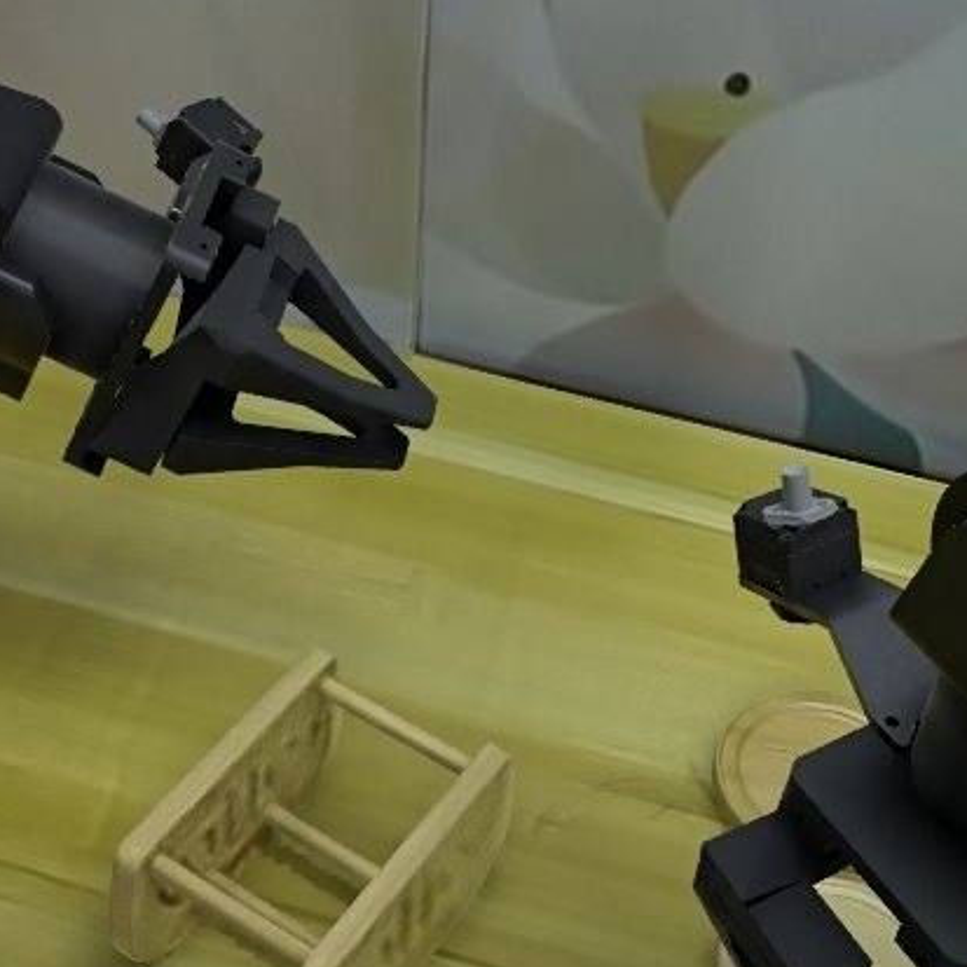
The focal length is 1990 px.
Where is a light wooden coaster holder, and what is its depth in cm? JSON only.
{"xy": [162, 876], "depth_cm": 59.6}
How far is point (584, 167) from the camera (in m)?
0.80
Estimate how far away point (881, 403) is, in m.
0.83
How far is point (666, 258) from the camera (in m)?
0.82
